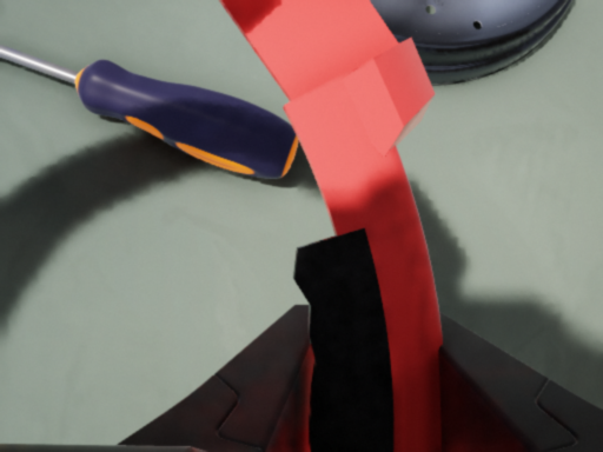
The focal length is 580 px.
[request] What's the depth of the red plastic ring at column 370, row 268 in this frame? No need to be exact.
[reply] about 0.08m
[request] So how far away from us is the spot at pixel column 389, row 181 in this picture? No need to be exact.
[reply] about 0.08m
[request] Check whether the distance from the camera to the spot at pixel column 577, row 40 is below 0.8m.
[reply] yes
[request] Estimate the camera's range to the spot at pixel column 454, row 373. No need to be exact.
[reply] about 0.08m
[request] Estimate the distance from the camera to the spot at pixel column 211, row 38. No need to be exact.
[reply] about 0.31m
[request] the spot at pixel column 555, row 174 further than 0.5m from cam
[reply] no
